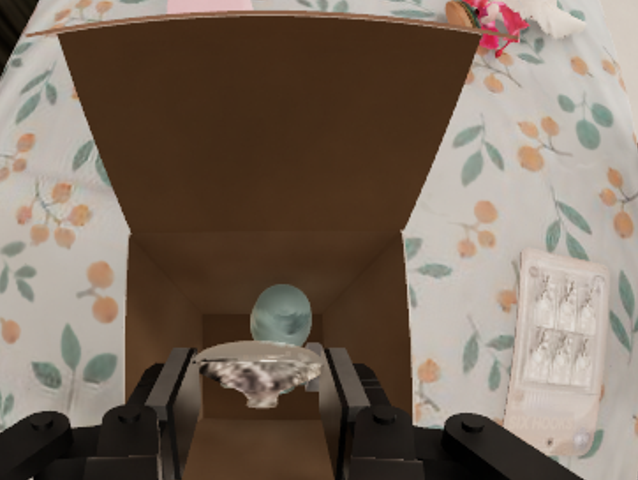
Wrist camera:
Is the silver spoon at pixel x=231, y=366 more distant from the camera than 100 millimeters? Yes or no? yes
The point at x=577, y=198 closer than 160 millimeters to the lens? Yes or no? no
Depth order question: does the point at x=446, y=322 come after the point at x=221, y=92 going away from the camera? Yes or no? yes
